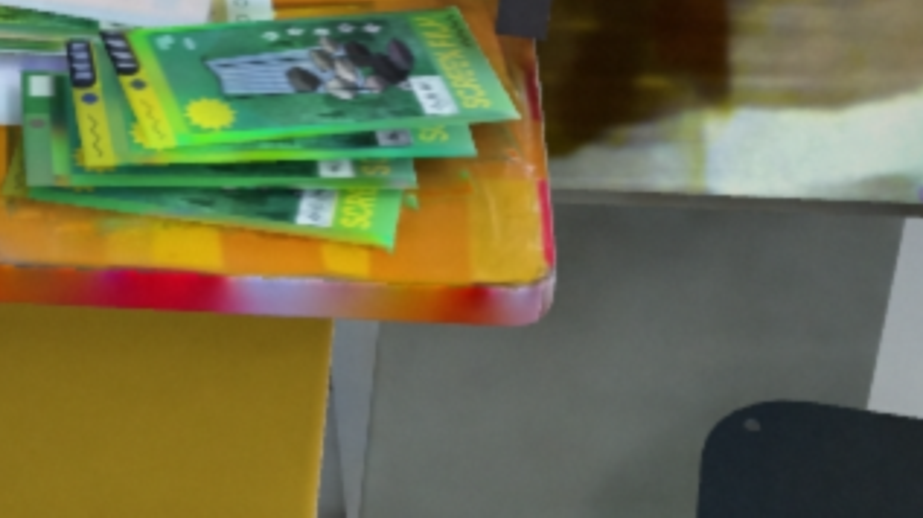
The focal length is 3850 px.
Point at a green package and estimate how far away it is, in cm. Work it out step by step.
Location: (318, 65)
Endpoints: (122, 90), (488, 63)
Span in the image = √((488 − 122)² + (90 − 63)²) = 367 px
True span ≈ 18.6 cm
Depth = focal length × true span ÷ span in the image = 3850 × 18.6 ÷ 367 = 195.1 cm
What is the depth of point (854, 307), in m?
2.866
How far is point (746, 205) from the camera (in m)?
2.575
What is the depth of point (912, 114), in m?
2.506
